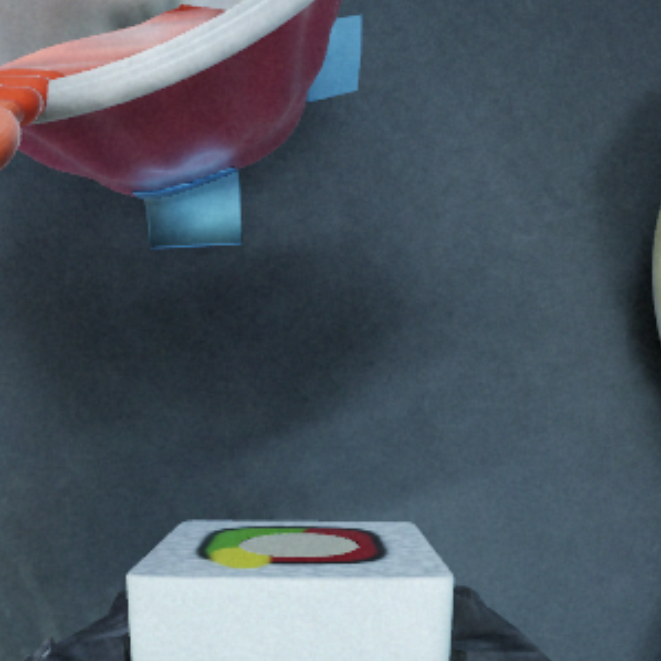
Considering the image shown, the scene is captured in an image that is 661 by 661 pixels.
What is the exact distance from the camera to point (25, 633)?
180 mm

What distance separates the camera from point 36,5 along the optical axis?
16.4 centimetres

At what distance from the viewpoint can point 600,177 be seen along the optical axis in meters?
0.197

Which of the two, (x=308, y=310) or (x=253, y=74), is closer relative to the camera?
(x=253, y=74)

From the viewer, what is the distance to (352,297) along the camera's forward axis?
19.1cm

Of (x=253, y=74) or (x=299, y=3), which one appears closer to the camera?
(x=299, y=3)

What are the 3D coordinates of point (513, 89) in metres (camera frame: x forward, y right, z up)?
(0.198, 0.052, 0.070)

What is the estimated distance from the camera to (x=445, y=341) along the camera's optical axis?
0.626ft

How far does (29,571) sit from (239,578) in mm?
136

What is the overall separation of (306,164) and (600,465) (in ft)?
0.375

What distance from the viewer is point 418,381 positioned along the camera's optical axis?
0.622 ft

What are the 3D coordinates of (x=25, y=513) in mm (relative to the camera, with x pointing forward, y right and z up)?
(183, -84, -48)

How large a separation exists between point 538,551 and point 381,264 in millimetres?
89

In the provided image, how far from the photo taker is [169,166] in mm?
138

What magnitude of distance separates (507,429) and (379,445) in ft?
0.115

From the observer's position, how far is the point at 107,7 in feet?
0.608

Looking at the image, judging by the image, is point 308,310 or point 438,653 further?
point 308,310
